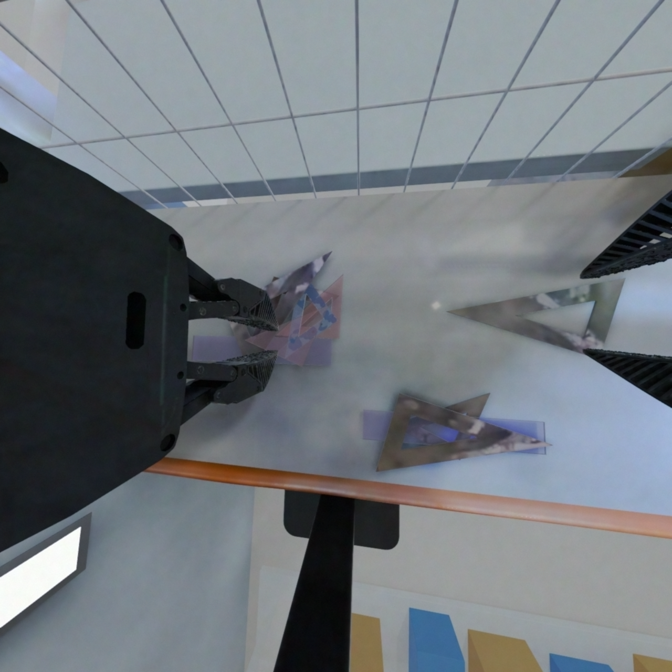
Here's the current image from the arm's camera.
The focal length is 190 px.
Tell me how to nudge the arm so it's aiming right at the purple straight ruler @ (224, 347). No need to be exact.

About 2 in to the left and 0 in down.

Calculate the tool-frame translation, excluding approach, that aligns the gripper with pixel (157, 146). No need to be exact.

Adjust 7 in to the left and 10 in up.

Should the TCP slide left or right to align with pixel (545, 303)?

Hmm, right.

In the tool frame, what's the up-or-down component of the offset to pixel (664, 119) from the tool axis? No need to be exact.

Roughly 8 in up.

